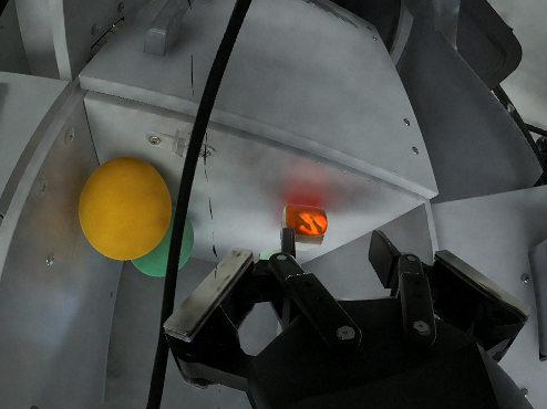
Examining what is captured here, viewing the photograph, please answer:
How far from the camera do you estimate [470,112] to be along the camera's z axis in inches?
7.20

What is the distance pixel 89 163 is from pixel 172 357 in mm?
281

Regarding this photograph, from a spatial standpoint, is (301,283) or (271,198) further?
(271,198)

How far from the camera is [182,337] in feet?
0.23

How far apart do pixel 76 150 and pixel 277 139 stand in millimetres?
118

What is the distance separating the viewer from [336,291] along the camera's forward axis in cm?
26.4

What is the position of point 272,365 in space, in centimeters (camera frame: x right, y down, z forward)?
(0.0, 4.6, 6.7)

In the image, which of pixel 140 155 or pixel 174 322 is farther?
pixel 140 155

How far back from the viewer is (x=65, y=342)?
132mm

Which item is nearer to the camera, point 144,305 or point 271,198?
point 271,198

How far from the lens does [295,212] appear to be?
178 millimetres

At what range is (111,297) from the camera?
276mm

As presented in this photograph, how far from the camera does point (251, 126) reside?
5.39 inches

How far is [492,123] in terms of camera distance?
16.5cm

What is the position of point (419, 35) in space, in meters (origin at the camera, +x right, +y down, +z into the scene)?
(0.157, -0.182, 0.216)

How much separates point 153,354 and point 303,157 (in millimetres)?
323

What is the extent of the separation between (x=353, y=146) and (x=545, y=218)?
0.591ft

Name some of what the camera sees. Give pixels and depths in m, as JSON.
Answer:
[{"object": "yellow ball", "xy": [114, 201], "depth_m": 0.129}]
